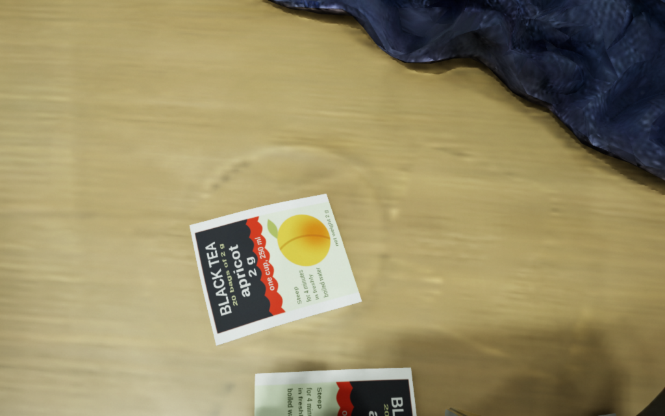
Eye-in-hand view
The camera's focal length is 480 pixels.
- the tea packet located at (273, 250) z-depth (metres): 0.22
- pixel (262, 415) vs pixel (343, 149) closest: pixel (262, 415)
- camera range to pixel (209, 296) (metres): 0.21
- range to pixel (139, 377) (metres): 0.19
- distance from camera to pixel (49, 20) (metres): 0.28
